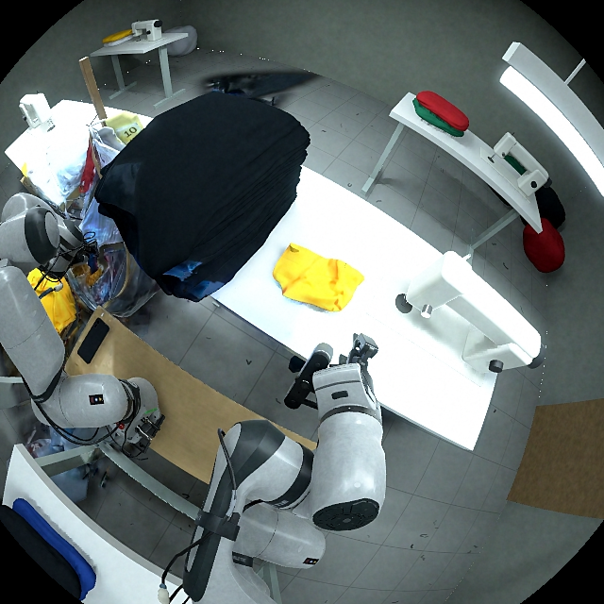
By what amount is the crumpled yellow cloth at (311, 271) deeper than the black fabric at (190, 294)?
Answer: approx. 85 millimeters
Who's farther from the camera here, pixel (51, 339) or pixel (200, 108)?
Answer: pixel (200, 108)
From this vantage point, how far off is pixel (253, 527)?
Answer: approx. 315 millimeters
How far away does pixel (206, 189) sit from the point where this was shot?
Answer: approx. 364 millimeters
